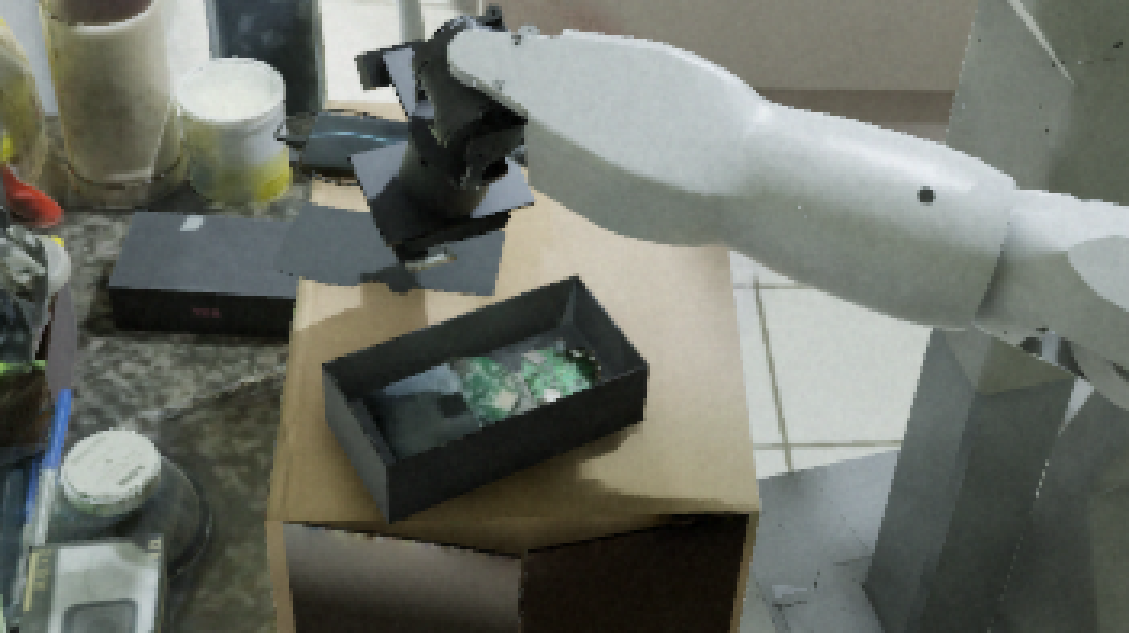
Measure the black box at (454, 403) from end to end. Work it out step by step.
True size ≈ 19.5 cm
Endpoints: (342, 449), (625, 334)
Size in pixels = √((625 − 342)² + (449 − 334)²) = 305 px
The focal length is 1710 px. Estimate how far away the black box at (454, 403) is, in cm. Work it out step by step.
Distance = focal length × true size / size in pixels = 1710 × 19.5 / 305 = 109.3 cm
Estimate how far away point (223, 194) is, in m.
1.668
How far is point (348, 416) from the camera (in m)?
1.051
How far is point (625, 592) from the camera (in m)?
1.111
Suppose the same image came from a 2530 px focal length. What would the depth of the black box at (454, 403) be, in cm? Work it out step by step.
Distance = focal length × true size / size in pixels = 2530 × 19.5 / 305 = 161.8 cm
